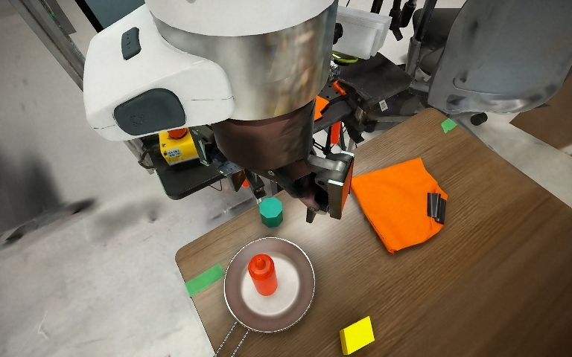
**Question:** closer one? the yellow block at pixel (361, 338) / the green octagonal block at pixel (269, 206)
**Answer:** the yellow block

**Question:** Please determine how far apart the orange squeeze bottle at pixel (264, 286) and the yellow block at pixel (361, 338) are. A rough figure will do.
**Answer:** 0.14 m

**Question:** quick q: the orange squeeze bottle at pixel (264, 286) under 0.6 m from the cam?
**Answer:** yes

**Question:** What is the true 3D distance from the silver pan at pixel (261, 312) to the surface at (502, 274)? A rough figure will do.
**Answer:** 0.38 m

**Question:** Next: the silver pan at pixel (261, 312) or the orange folded cloth at pixel (404, 189), which is closer to the camera?
**Answer:** the silver pan

**Question:** The surface at (424, 218) farther than the surface at (232, 168) by? A rough figure will do.
**Answer:** 0.21 m

**Question:** Compared with the surface at (502, 274), is the surface at (309, 160) closer to the camera?
**Answer:** yes

**Question:** Determine the distance from the orange folded cloth at pixel (404, 189) to the green octagonal block at pixel (269, 206). A rough figure will do.
**Answer:** 0.25 m

